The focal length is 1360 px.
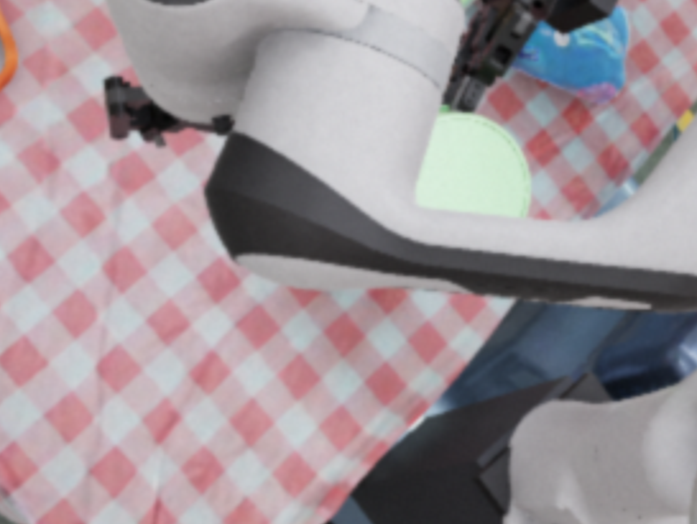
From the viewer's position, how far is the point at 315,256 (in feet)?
2.123

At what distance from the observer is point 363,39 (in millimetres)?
652

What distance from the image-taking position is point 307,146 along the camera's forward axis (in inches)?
25.31

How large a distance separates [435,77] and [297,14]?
77 millimetres

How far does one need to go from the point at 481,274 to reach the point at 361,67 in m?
0.113

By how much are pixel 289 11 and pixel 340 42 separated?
2.8 centimetres

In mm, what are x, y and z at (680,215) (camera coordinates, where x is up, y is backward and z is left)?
(22, -631, -156)

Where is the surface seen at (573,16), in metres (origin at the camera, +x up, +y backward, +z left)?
(0.227, -1.253, -0.208)

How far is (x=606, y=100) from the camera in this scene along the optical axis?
1.448 m

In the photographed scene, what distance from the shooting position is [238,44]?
2.204 ft

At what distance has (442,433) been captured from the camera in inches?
60.20

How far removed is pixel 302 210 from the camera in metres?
0.635

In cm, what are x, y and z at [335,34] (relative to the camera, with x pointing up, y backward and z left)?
(10.8, -65.2, 0.6)

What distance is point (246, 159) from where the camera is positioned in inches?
25.62

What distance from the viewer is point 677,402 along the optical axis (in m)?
1.104

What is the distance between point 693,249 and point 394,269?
142 millimetres

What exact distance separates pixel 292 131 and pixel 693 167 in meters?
0.190
